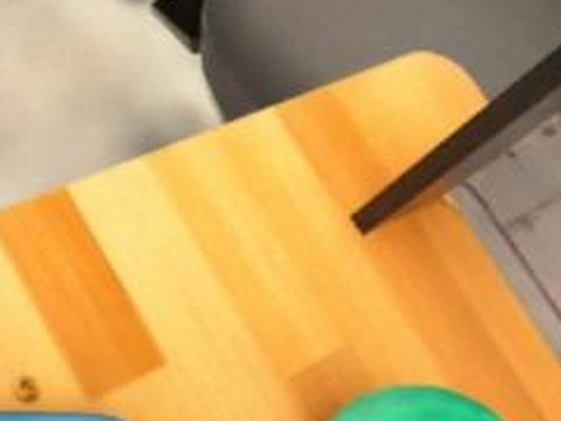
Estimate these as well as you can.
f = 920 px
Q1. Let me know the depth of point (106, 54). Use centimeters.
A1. around 105.4cm

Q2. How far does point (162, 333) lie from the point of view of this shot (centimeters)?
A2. around 28.5cm

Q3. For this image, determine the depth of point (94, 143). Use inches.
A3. around 39.1in

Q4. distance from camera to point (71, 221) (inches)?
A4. around 11.3in

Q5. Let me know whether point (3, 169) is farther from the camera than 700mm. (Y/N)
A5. Y

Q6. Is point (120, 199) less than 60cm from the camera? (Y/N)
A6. Y

